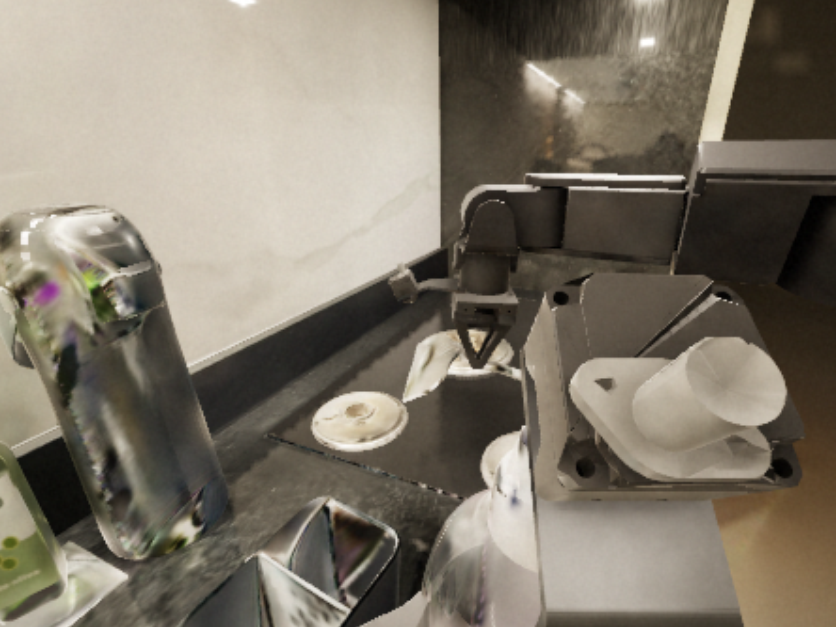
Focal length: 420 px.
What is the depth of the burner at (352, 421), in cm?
58.3
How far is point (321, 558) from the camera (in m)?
0.331
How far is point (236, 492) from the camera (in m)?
0.477
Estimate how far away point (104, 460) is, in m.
0.355
